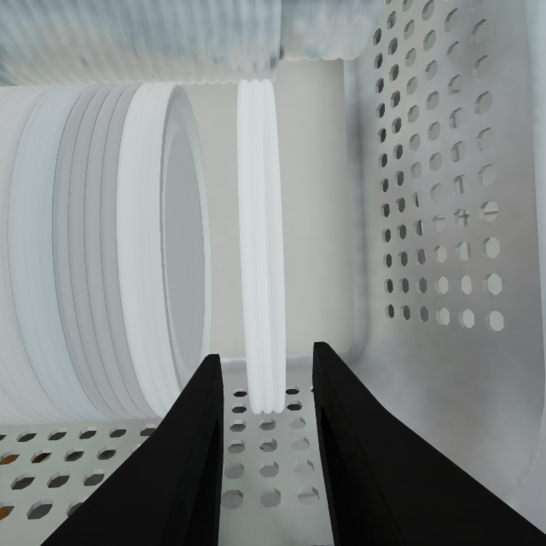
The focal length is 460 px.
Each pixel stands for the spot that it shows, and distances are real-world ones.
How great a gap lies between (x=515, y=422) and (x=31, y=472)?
0.160 metres

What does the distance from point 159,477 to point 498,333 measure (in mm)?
119

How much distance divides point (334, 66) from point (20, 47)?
150 mm

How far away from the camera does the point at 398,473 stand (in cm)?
6.1

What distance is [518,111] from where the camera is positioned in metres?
0.135

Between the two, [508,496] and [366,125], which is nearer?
[508,496]

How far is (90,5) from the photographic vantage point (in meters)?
0.145

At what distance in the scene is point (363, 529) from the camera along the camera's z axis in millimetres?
90

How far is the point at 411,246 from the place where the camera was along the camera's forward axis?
19.4 cm

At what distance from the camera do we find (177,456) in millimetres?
71

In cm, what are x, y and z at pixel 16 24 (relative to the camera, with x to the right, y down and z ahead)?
(-8.4, -8.1, 15.0)

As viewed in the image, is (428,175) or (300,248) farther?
(300,248)

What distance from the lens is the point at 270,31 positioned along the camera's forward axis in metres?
0.156

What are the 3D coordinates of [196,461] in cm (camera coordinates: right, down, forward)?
(-1.3, 3.1, 7.6)

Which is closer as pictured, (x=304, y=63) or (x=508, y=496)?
(x=508, y=496)

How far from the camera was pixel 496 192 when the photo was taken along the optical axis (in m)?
0.145

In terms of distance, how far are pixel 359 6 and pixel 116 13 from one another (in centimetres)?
8.4
